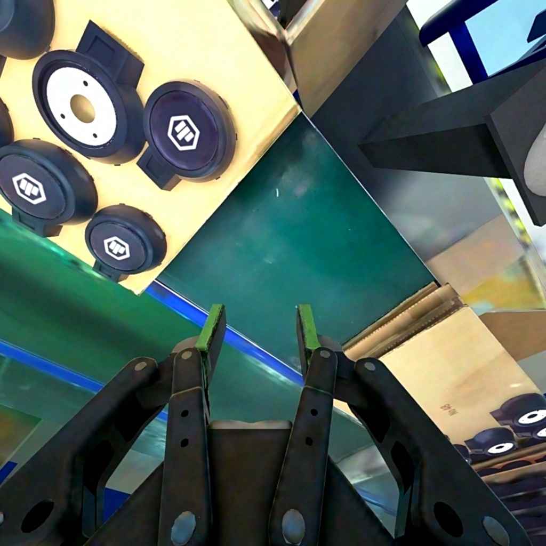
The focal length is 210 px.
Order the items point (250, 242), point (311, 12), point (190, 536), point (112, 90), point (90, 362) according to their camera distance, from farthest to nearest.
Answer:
point (90, 362), point (250, 242), point (311, 12), point (112, 90), point (190, 536)

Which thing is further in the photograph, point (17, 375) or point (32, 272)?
point (17, 375)

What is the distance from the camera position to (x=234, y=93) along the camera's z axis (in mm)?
219

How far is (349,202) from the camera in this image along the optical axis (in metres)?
0.37

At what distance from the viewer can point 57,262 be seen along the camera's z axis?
16.68 inches

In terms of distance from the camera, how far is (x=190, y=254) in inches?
16.38

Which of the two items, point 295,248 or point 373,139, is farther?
point 373,139

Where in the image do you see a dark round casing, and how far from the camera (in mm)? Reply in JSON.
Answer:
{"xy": [111, 241], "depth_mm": 256}

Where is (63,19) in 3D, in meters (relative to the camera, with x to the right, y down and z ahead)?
(-0.189, -0.228, 0.189)

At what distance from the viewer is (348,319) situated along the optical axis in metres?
0.50

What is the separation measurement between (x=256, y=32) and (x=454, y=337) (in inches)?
22.65

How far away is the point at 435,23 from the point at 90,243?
1.24m

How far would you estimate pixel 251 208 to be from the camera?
1.227 ft

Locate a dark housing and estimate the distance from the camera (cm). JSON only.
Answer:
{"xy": [118, 72], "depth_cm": 19.1}

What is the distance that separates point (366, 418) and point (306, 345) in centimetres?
4.0

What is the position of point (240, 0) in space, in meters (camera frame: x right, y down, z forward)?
(-0.036, -0.299, 0.230)

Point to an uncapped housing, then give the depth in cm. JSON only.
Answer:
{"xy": [527, 413], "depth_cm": 47.0}

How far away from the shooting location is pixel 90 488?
0.07m

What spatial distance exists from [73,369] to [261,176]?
0.72 metres

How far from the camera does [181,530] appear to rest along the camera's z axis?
0.05m
